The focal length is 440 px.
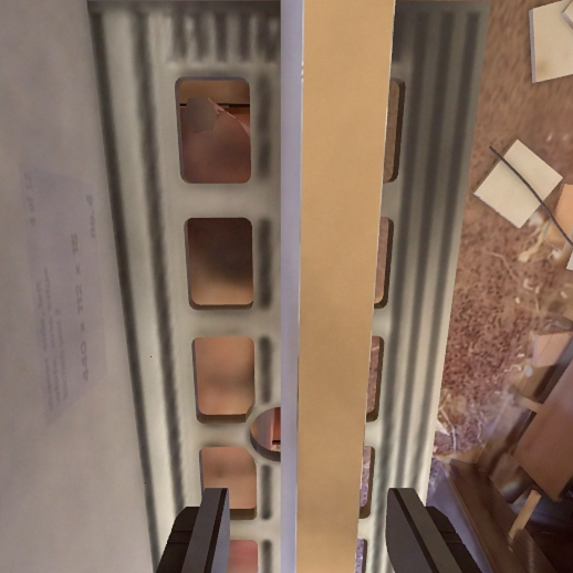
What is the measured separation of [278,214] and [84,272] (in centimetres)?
8.4

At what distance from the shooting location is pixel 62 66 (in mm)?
149

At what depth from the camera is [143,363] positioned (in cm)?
21.2

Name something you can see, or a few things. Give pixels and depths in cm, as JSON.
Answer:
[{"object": "cream wood offcut", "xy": [547, 48], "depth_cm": 95.5}]

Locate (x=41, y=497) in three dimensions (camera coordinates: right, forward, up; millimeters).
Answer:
(-74, 126, -63)

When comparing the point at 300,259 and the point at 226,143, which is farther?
the point at 226,143

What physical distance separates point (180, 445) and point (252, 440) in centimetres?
3.8

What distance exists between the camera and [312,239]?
3.34 inches

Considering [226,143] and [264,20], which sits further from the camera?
[226,143]

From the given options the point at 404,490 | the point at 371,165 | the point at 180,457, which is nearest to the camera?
the point at 371,165

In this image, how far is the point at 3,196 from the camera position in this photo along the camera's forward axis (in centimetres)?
11.3

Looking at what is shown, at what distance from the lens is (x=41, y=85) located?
0.14 metres

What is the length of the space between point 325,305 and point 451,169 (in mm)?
136

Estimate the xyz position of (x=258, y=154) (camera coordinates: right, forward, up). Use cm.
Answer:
(-1.2, 19.0, 5.6)

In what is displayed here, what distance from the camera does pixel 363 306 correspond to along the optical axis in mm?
89

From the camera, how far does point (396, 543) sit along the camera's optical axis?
121 millimetres

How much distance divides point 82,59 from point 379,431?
0.699ft

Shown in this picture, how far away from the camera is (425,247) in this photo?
0.668ft
